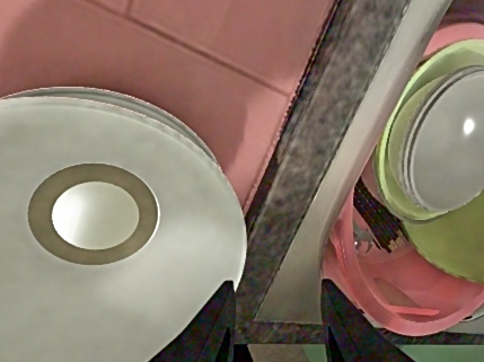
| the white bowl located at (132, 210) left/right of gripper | left |
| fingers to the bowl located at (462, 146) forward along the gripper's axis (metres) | 0.290 |
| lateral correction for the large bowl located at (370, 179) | right |
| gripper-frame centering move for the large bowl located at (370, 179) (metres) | right by 0.114 and down by 0.064 |
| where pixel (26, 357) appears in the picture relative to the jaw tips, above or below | below |
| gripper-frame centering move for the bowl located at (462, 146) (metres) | right by 0.239 and down by 0.038 |
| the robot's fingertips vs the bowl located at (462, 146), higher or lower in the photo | lower |
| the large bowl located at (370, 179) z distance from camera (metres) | 0.345 |
